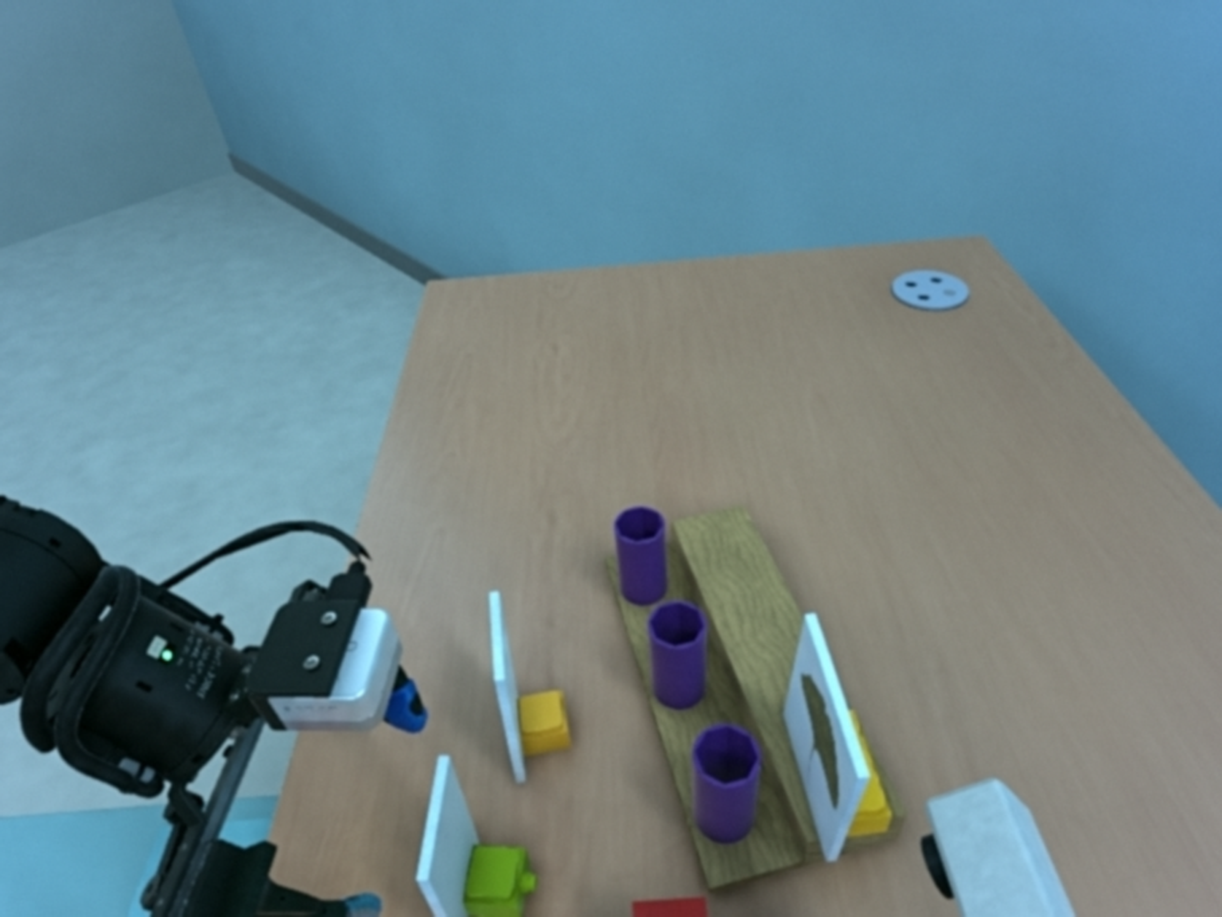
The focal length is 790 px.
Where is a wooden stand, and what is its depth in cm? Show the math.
Pixel: (718, 706)
Endpoints: (681, 519), (791, 869)
Apparent size = √((791 − 681)² + (869 − 519)²) = 367 px
Actual size ≈ 25.4 cm
Distance = focal length × actual size / apparent size = 790 × 25.4 / 367 = 54.7 cm
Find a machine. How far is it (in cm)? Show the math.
Pixel: (1011, 860)
Endpoints: (935, 886), (1042, 840)
Apparent size = √((1042 − 935)² + (886 − 840)²) = 116 px
Actual size ≈ 4.2 cm
Distance = focal length × actual size / apparent size = 790 × 4.2 / 116 = 28.6 cm
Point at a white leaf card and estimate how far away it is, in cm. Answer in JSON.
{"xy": [482, 873], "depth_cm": 44.3}
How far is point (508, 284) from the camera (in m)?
0.998
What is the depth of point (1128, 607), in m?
0.572
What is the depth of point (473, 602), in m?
0.619
